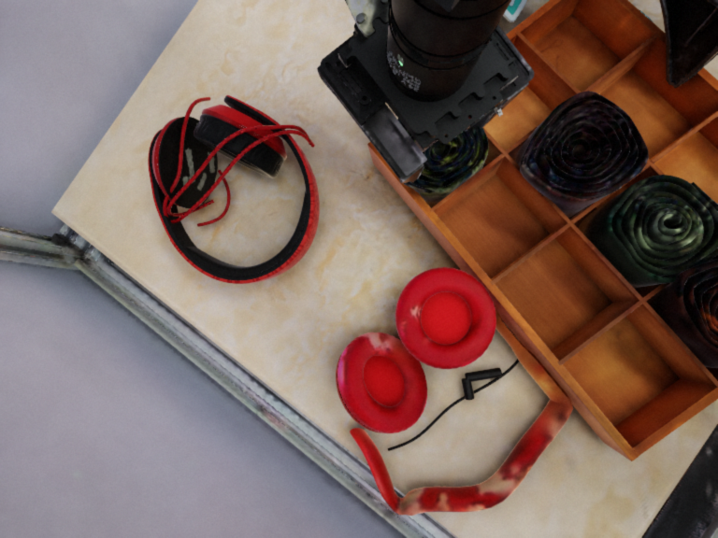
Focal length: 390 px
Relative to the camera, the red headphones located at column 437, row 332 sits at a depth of 13.9 in.
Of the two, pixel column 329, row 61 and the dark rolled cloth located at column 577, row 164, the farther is the dark rolled cloth located at column 577, row 164.
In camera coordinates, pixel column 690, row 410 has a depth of 12.1 in.
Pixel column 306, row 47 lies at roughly 17.9 in from the camera.
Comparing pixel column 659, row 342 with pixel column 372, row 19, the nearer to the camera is pixel column 372, row 19.
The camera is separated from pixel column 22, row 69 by 14.8 in.
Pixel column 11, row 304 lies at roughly 15.1 in from the camera.
